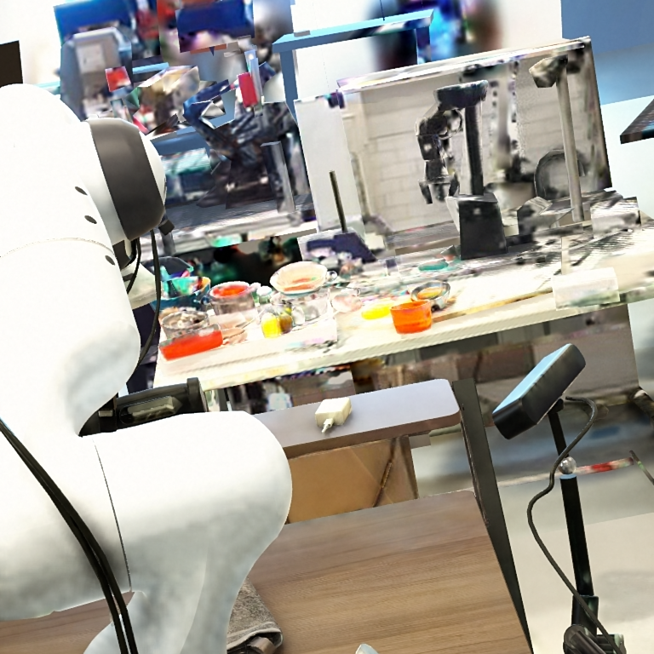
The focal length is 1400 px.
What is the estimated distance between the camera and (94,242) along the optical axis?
1030 mm

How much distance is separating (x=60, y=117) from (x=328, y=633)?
677 millimetres

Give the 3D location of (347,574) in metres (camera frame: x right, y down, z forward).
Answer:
(0.025, 0.301, 1.703)

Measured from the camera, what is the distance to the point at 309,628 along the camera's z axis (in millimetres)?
1594

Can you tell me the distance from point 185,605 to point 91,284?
0.237 m

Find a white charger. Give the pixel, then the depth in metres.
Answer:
[325,410], 1.827 metres

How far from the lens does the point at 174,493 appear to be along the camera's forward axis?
3.044 feet

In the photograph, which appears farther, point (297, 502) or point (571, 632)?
point (297, 502)

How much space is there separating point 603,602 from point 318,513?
0.657 meters

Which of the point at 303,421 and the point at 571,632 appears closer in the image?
the point at 571,632

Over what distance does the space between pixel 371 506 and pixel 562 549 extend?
1.448 ft

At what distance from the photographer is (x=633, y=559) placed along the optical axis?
3.050 metres

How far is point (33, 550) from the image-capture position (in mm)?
906

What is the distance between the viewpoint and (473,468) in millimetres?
1805

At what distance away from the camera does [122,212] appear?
114.4 cm

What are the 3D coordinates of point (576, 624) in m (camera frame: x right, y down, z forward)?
(0.233, 0.279, 1.310)

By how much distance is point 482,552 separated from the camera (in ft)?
5.552

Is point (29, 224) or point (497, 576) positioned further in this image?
point (497, 576)
